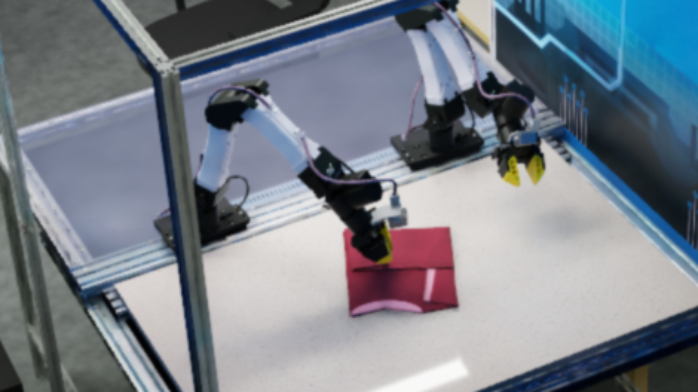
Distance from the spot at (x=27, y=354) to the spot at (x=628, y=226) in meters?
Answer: 1.83 metres
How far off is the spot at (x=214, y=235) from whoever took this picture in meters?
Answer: 4.56 metres
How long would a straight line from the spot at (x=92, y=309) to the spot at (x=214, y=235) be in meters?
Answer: 0.32 metres
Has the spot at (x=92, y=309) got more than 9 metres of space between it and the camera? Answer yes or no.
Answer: No
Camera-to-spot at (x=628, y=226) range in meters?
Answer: 4.53 metres
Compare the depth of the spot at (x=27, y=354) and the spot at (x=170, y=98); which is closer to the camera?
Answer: The spot at (x=170, y=98)
